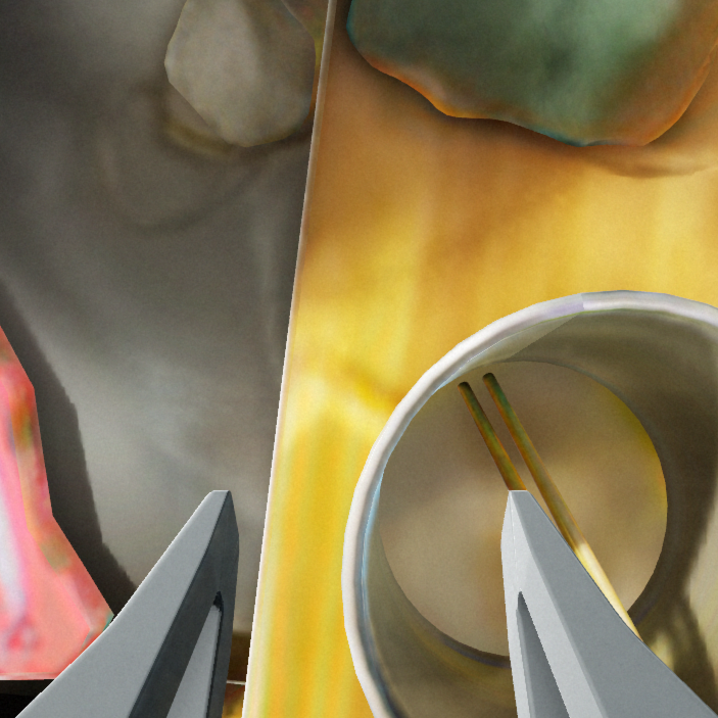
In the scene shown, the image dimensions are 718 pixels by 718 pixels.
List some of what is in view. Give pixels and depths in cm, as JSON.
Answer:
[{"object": "chopstick", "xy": [492, 447], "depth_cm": 23.0}]

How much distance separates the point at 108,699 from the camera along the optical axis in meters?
0.080

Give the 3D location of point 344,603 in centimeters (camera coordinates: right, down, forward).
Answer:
(-0.3, 5.1, 16.3)

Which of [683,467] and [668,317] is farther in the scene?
[683,467]

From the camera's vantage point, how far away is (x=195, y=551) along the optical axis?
0.105 metres

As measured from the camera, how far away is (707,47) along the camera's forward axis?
22.4cm

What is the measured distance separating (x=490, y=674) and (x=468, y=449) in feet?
0.222

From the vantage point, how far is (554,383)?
9.92 inches

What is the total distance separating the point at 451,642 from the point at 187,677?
0.490 feet

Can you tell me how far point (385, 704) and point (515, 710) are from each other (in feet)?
0.230

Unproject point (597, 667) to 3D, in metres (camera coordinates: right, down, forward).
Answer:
(0.026, 0.033, 0.083)

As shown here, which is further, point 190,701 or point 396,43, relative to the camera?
point 396,43

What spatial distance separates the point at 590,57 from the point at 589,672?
0.195m

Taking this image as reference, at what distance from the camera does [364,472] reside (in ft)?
0.537

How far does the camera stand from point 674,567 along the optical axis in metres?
0.243

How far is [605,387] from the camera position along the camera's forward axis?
25.3 centimetres

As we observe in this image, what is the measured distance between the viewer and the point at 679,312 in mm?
167

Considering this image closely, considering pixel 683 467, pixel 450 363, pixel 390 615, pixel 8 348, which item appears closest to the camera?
pixel 450 363
